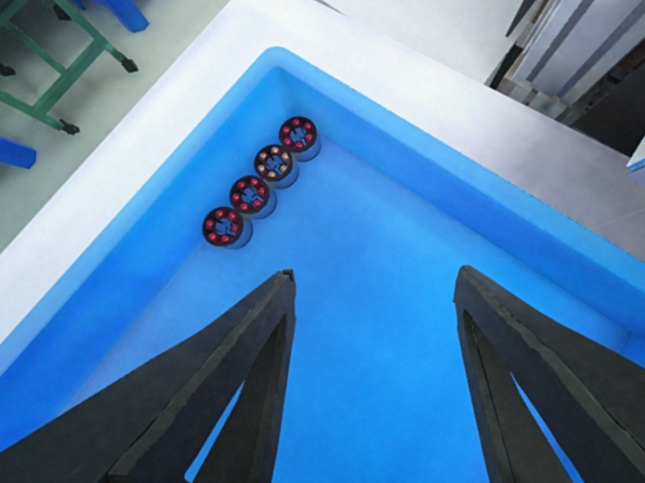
Input: Gripper aimed at the black rimmed cylinder at pixel [312, 138], within 1 inch? Write 1 for yes and 0 for no.
Output: 0
Input: Give the lateral move that would center the gripper on point [17, 321]. Reply in plain English.
Output: Best guess: 12.8 inches left.
Input: What direction, left or right, puts the gripper in line with point [450, 332]? Reply in plain English.
Output: Right, judging by the image.
Input: How far are you from point [317, 220]? Measure from the fingertips. Reply in plain English.
Output: Around 7.1 inches, I'd say.
Input: Along the direction of approach, how far does the black rimmed cylinder at pixel [312, 138] lie ahead of the tips? Reply in plain English.
Output: About 7.4 inches.
